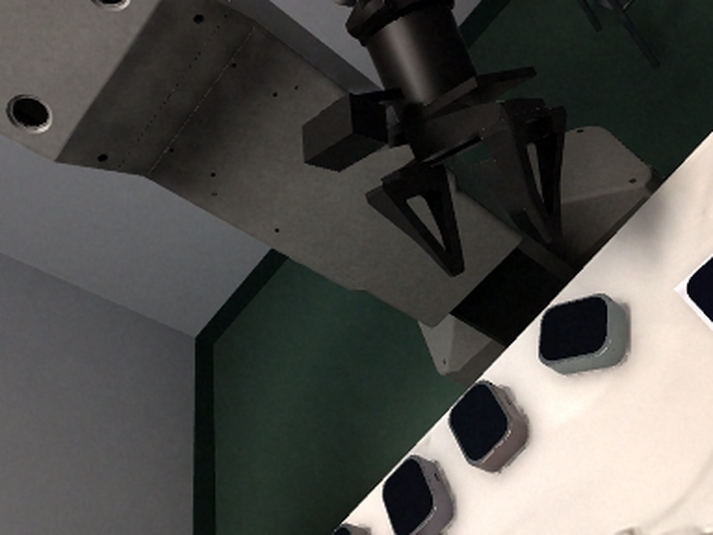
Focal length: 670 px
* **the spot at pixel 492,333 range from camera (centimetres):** 88.6
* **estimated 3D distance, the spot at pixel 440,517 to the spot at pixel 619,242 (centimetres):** 23.6
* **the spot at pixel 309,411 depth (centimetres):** 210.5
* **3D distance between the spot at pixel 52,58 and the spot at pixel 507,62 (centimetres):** 182.5
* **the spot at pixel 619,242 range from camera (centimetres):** 48.0
